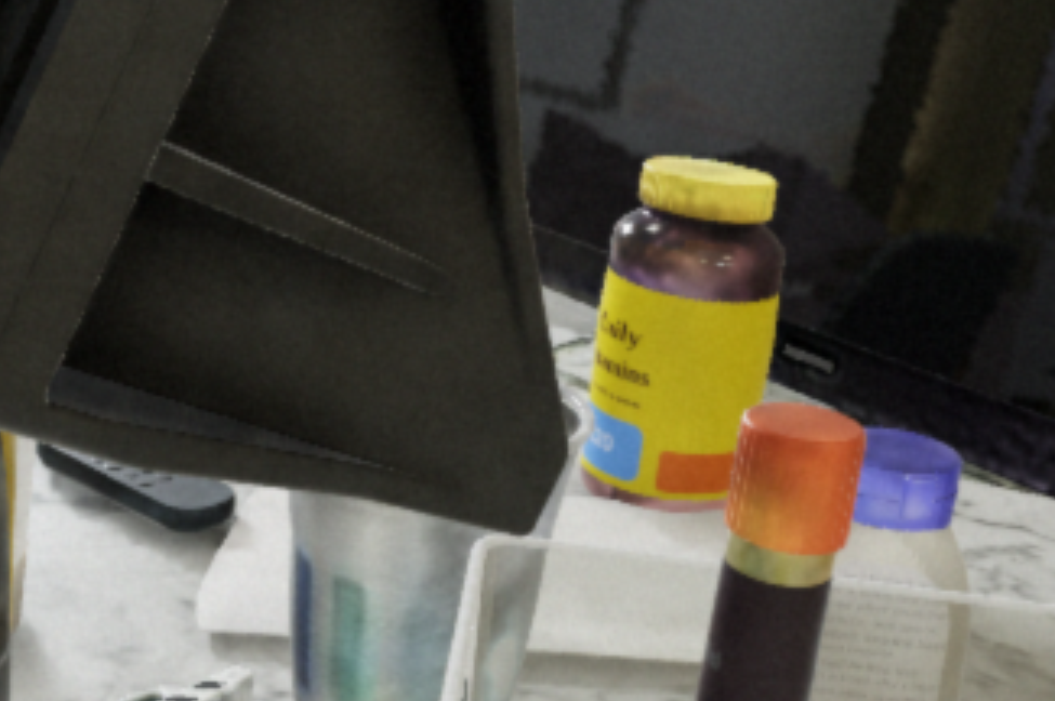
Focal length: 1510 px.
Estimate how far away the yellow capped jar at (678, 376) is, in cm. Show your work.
Physical span ≈ 13.6 cm
Opposite edges: (659, 512), (701, 217)
Apparent span = √((701 − 659)² + (512 − 217)²) = 298 px
Distance from the camera = focal length × physical span / apparent span = 1510 × 13.6 / 298 = 68.9 cm
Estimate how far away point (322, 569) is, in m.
0.441
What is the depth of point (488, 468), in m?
0.170
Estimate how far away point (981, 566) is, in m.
0.698
